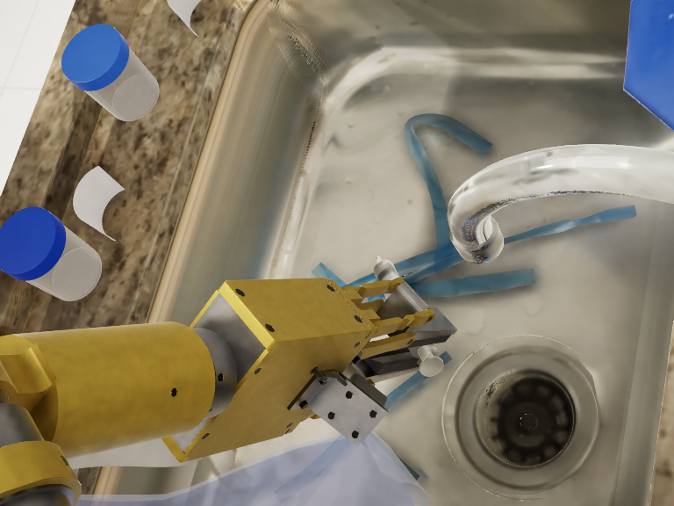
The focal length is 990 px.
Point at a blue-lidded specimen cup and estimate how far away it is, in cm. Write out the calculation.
Pixel: (86, 266)
Edges: (53, 295), (87, 244)
Size in pixels = √((87 − 53)² + (295 − 244)²) = 61 px
True size ≈ 3.9 cm
Distance from the camera = focal length × true size / size in pixels = 990 × 3.9 / 61 = 63.3 cm
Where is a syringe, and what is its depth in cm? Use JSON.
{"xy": [426, 364], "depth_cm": 62.7}
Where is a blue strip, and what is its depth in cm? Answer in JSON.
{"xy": [522, 277], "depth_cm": 71.3}
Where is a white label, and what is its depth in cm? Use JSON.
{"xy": [91, 202], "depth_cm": 65.6}
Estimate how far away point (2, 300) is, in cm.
64.0
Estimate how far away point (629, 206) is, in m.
0.709
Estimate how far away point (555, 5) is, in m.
0.710
